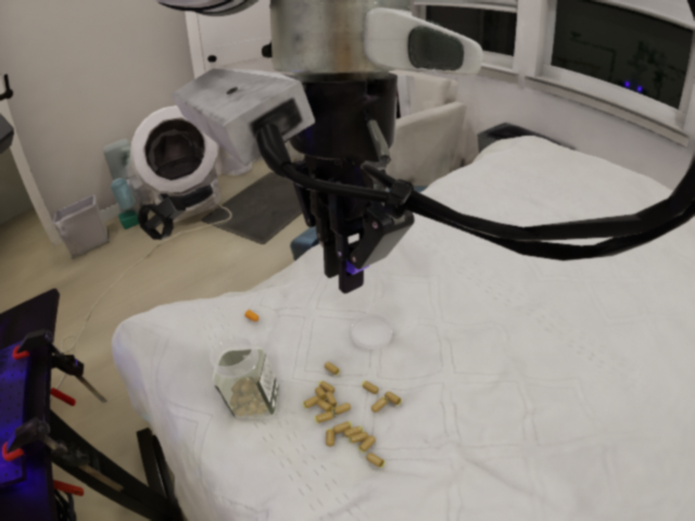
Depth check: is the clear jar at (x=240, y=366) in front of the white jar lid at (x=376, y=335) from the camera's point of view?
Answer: Yes.
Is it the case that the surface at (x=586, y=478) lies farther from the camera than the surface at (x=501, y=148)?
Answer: No.
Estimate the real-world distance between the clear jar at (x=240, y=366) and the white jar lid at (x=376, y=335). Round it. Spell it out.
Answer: Twenty-three centimetres.
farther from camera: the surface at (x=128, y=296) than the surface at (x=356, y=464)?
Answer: Yes.
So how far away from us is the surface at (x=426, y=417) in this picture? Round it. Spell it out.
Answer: Forty-four centimetres.
